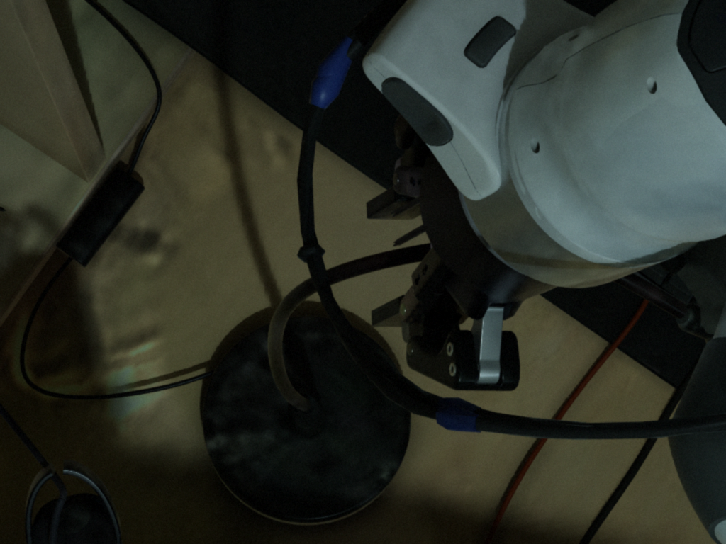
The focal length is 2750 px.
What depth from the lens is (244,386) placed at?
5.154 ft

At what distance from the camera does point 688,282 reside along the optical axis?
1.04m

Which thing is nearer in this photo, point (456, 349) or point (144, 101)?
point (456, 349)

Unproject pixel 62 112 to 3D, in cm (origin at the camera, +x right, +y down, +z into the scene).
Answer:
(-15.5, -8.2, 141.5)

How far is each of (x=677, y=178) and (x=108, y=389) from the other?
756 mm

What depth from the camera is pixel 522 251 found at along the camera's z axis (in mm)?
991

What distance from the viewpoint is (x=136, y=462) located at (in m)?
1.58

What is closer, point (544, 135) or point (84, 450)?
point (544, 135)

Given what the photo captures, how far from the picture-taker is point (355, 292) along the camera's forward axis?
63.06 inches

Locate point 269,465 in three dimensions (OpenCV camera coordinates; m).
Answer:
(-0.053, 0.110, 1.564)

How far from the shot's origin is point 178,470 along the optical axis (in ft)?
5.19

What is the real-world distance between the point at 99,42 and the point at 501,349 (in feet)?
1.90

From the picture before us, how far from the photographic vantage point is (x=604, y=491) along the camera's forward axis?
62.40 inches

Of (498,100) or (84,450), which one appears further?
(84,450)

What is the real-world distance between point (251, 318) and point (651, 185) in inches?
28.47

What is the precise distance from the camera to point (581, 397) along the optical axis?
159.4cm

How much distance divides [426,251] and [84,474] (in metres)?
0.23
